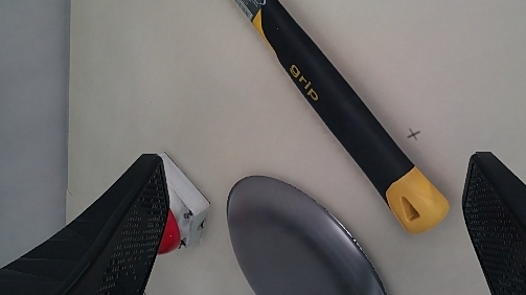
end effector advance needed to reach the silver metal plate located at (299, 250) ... 0.17 m
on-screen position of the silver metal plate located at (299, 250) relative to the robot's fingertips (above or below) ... below
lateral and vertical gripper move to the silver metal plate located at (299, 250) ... left 0.01 m and down 0.22 m
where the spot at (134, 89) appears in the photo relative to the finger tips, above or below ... above
